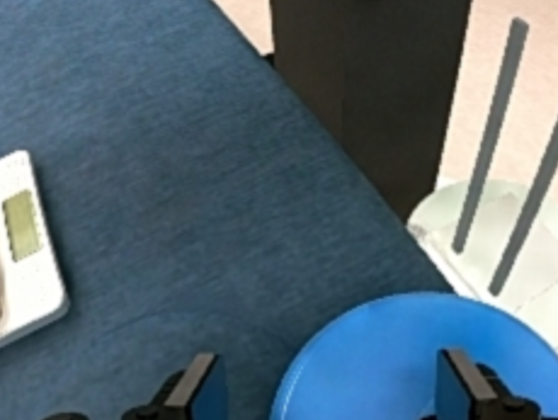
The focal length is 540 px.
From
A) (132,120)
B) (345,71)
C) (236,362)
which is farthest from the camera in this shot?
(345,71)

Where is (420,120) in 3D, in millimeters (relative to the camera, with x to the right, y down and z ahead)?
(146, -95, 540)

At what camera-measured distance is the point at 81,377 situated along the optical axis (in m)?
0.18

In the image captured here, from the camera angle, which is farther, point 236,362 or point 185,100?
point 185,100

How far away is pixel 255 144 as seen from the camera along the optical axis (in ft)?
0.84

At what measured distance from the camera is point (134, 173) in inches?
9.85

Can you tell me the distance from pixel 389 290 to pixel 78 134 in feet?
0.60

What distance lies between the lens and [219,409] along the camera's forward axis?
140 millimetres

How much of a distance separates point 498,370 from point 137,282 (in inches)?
5.52

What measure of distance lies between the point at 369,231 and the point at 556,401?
10.0 centimetres

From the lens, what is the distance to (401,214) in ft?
2.14

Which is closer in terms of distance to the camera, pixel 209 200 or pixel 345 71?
pixel 209 200

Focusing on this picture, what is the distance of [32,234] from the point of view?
21.7cm

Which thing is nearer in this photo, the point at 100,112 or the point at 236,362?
the point at 236,362

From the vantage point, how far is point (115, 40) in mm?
336

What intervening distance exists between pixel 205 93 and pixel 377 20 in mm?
202

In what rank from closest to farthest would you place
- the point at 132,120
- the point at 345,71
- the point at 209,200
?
the point at 209,200 < the point at 132,120 < the point at 345,71

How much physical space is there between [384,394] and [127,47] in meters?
0.27

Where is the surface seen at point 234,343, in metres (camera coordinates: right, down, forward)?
(-0.017, 0.048, 0.189)

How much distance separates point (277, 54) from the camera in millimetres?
562

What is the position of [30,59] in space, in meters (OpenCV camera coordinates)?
(-0.172, -0.105, 0.335)

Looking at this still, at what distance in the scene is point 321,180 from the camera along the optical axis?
9.33 inches

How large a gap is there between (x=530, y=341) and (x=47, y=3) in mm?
417
